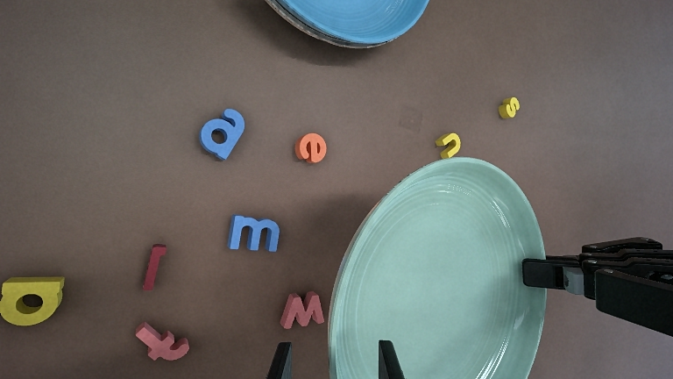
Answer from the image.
how should the end effector move to reach the yellow letter near (18, 289), relative to itself
Use cm. -> left 17.9 centimeters; up 2.5 centimeters; forward 2.8 centimeters
how much further does the gripper need to advance to be level with the surface at (161, 217)
Use cm. -> approximately 7.4 centimeters
How far should you strafe to line up with the orange round letter near (315, 150)? Use cm. -> left 1.7 centimeters
For the fingertips, which is closer: the surface at (320, 67) or the red thin letter near (149, 279)? -> the red thin letter near (149, 279)
Say whether the surface at (161, 217) is left of the gripper. Return a boolean. -> true
I'm trying to aim at the surface at (198, 12) — tell me the sideways and up/down shift. Use cm. -> left 9.9 centimeters; up 20.6 centimeters
How much farther forward along the approach axis is the orange round letter near (315, 150) than the fingertips? Use cm. -> approximately 12.0 centimeters
